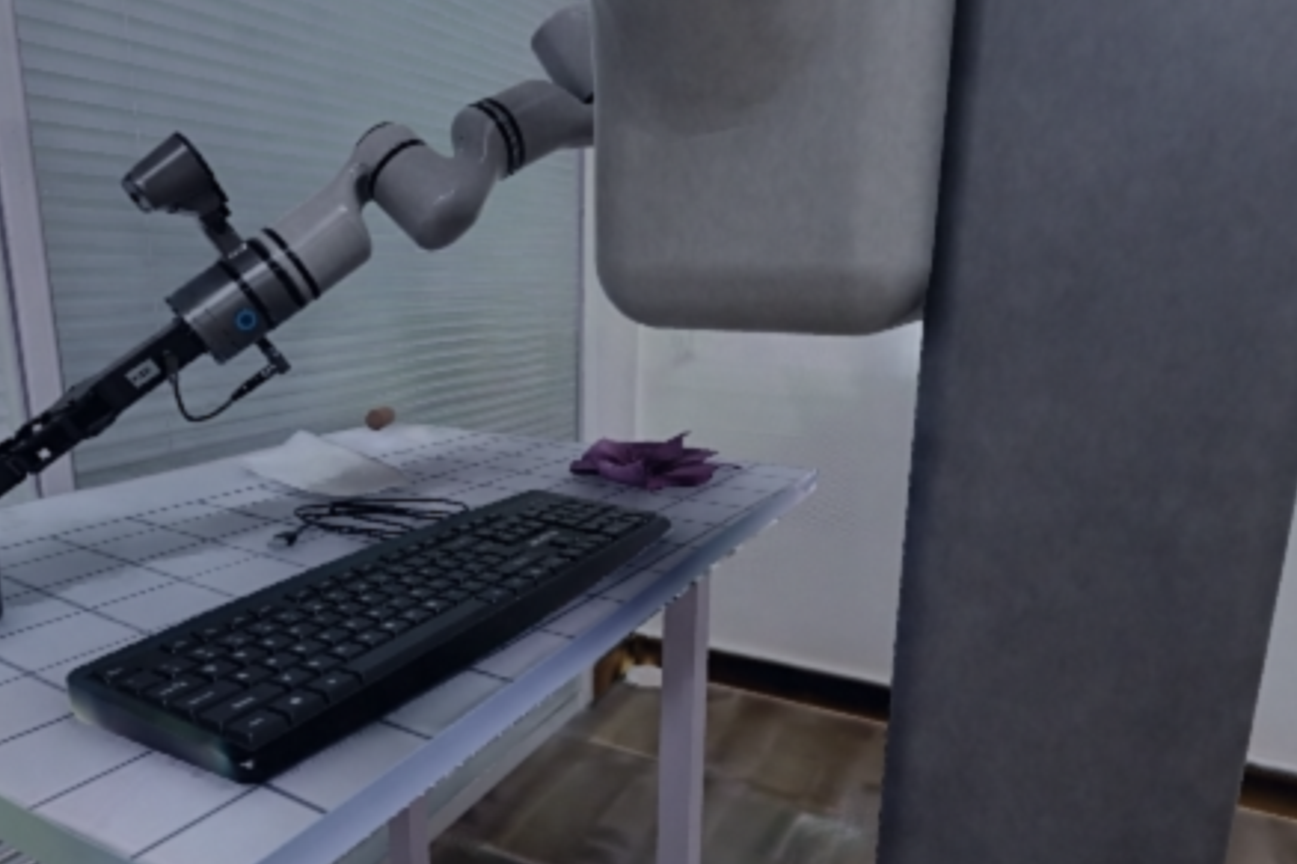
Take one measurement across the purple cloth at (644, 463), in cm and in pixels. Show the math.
Physical size ≈ 14.6 cm
Edge pixels: (570, 468), (705, 459)
Apparent size = √((705 - 570)² + (468 - 459)²) = 135 px
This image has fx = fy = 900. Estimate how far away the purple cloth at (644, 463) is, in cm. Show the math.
Depth = focal length · physical size / apparent size = 900 · 14.6 / 135 = 97.3 cm
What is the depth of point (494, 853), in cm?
154.4
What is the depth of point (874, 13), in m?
0.40
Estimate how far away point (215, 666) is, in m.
0.47
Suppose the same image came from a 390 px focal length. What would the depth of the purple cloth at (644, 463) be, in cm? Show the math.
Depth = focal length · physical size / apparent size = 390 · 14.6 / 135 = 42.2 cm
